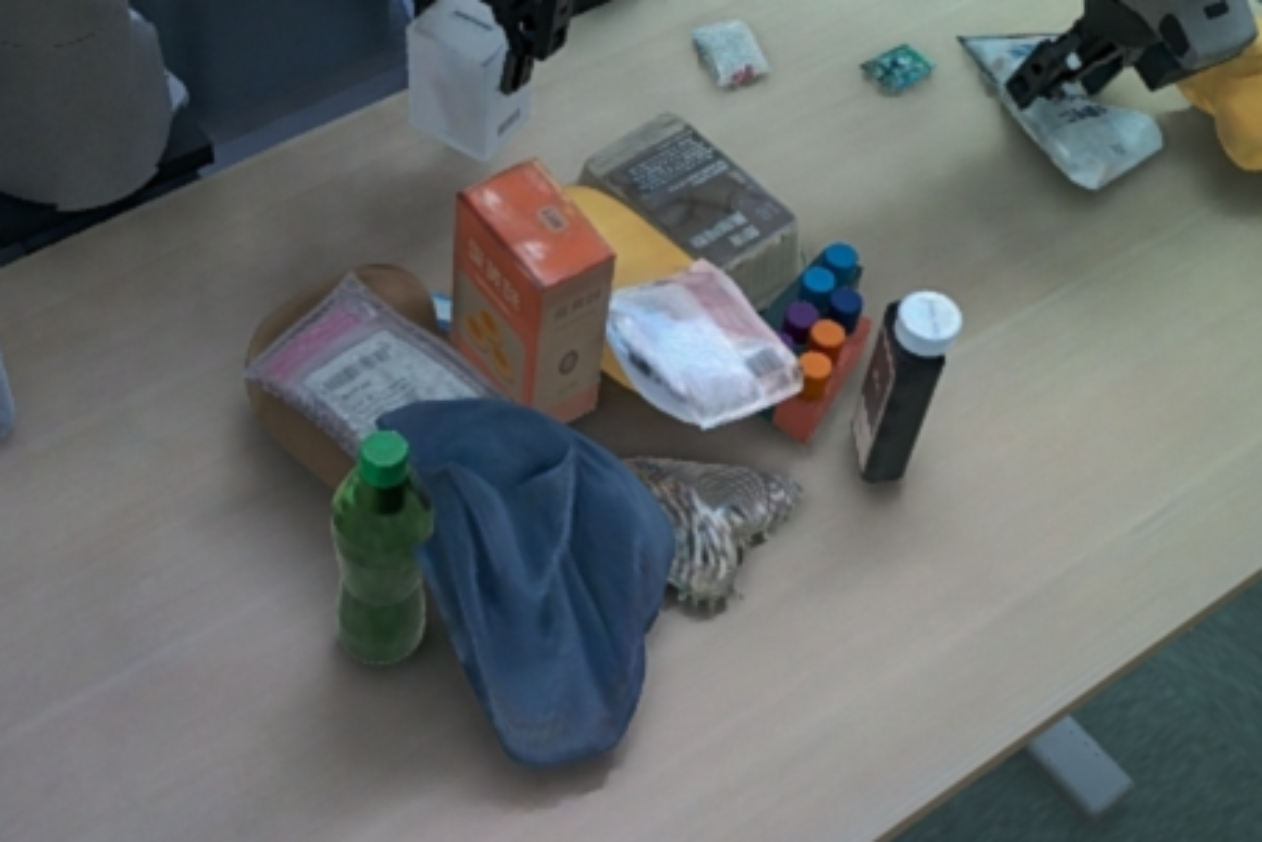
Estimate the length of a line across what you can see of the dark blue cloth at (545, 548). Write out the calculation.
True size: about 23.2 cm
Edges: (482, 397), (624, 733)
Size in the image = sqrt((624 - 482)^2 + (733 - 397)^2) = 365 px
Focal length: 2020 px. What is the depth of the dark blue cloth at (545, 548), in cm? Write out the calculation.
Depth = focal length * true size / size in the image = 2020 * 23.2 / 365 = 128.4 cm
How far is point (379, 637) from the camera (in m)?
1.256
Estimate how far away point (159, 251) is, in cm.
145.1
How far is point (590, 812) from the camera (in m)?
1.255
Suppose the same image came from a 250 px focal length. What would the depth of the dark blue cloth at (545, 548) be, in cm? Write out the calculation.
Depth = focal length * true size / size in the image = 250 * 23.2 / 365 = 15.9 cm
